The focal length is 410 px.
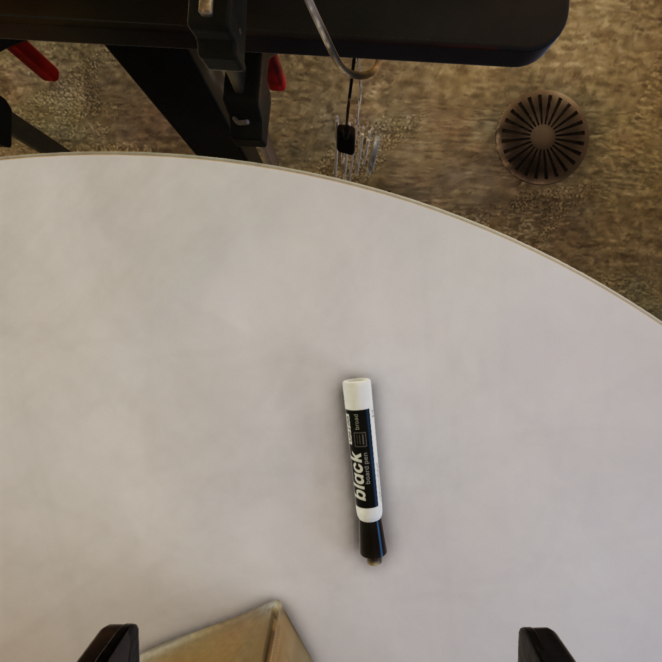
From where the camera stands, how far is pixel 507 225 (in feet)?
3.236

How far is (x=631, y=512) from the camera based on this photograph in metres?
0.280

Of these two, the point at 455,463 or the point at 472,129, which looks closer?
the point at 455,463

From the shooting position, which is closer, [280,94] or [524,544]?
[524,544]

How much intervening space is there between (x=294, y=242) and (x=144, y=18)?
0.529 feet

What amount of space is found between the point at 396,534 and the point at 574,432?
14.0cm

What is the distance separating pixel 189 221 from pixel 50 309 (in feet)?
0.365

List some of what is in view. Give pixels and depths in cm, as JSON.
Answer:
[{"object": "black marker", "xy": [367, 443], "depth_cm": 26.1}]

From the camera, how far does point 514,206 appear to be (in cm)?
98.5

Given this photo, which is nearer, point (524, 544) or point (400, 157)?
point (524, 544)

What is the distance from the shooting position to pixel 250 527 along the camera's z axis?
0.922 ft

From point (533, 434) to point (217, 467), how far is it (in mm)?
216

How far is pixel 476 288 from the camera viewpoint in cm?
27.4

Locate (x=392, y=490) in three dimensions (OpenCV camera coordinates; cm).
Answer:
(4.2, 10.9, 28.0)

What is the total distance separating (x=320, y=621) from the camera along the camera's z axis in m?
0.284

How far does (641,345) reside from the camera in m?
0.275

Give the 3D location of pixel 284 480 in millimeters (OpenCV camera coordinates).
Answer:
(-32, 102, 280)

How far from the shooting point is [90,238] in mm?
273
